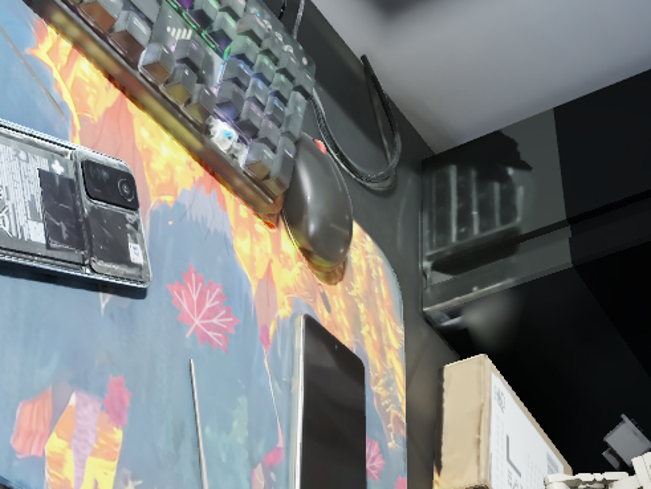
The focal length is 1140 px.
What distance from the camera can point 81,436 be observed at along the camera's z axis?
53.0 cm

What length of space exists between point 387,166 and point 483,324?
0.501ft

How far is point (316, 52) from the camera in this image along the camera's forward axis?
3.043 feet

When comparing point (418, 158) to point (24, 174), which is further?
point (418, 158)

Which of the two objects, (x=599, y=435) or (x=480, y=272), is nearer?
(x=480, y=272)

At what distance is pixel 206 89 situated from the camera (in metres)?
0.681

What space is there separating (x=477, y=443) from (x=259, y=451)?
0.817ft

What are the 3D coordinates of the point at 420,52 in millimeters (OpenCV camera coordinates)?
(85, -171, 1016)

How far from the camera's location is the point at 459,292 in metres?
0.925

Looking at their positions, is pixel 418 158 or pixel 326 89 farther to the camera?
pixel 418 158

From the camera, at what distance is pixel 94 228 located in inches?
22.85

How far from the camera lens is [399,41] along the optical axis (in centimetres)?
100.7

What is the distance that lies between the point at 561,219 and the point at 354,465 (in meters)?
0.298

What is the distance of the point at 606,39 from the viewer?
100.0 cm

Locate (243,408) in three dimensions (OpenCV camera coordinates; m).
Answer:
(-0.047, 0.094, 0.655)

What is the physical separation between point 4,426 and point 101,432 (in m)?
0.062

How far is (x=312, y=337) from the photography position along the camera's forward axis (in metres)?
0.737
